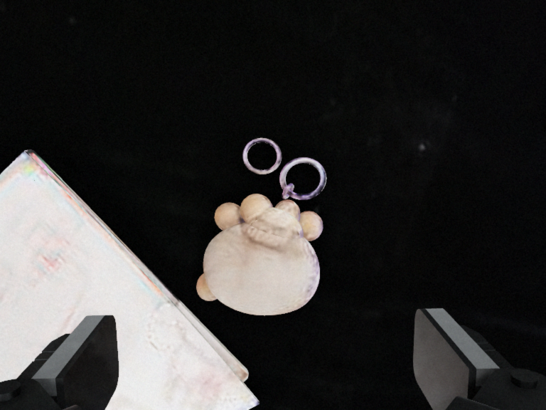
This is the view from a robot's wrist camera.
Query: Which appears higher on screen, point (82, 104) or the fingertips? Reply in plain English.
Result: In the image, point (82, 104) appears higher than the fingertips.
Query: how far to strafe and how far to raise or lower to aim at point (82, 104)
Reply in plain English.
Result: To point right at point (82, 104), I need to shift 11 centimetres left and 7 centimetres up.
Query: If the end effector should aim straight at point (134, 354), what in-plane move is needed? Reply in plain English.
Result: To center point (134, 354) on the tool axis, the gripper moves 8 centimetres left and 9 centimetres down.
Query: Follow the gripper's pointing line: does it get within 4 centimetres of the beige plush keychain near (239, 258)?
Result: yes
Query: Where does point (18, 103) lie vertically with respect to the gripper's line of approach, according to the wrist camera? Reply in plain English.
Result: Measured in the wrist cam image, point (18, 103)'s vertical distance from the end effector's aim line is 7 centimetres up.
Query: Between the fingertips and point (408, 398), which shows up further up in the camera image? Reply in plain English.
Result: In the camera image, the fingertips appear further up.
